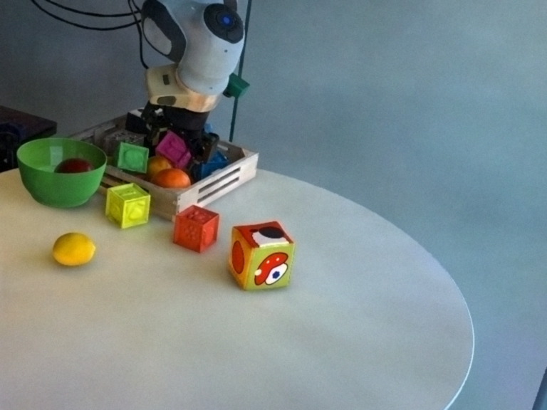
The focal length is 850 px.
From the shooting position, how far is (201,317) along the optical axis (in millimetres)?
1249

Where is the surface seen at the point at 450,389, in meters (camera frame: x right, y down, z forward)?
(0.246, 0.256, 1.184)

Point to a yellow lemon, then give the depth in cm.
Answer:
[70,253], 128.5 cm

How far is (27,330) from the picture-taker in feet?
3.804

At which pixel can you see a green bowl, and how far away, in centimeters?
(32,158), 151.6 centimeters

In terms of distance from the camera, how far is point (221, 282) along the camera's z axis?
134.5 centimetres

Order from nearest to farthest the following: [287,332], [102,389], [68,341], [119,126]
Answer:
[102,389]
[68,341]
[287,332]
[119,126]

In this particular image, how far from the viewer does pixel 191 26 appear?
1.333 m

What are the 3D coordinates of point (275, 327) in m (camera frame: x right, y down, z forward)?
(0.004, 0.181, 1.254)

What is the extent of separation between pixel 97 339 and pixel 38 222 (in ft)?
1.118

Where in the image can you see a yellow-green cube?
(122,212)

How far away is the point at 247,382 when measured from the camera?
1.130m

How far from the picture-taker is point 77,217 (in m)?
1.463

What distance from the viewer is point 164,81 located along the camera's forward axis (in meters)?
1.411

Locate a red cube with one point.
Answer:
[199,228]

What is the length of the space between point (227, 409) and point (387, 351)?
0.283 m

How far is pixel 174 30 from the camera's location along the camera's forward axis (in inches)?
52.92

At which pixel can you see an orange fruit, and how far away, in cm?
(172,175), 150.5 cm

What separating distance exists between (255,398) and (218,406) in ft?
0.173

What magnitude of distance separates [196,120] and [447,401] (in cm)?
63.5

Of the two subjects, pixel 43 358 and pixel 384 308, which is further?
pixel 384 308

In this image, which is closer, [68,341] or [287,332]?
[68,341]
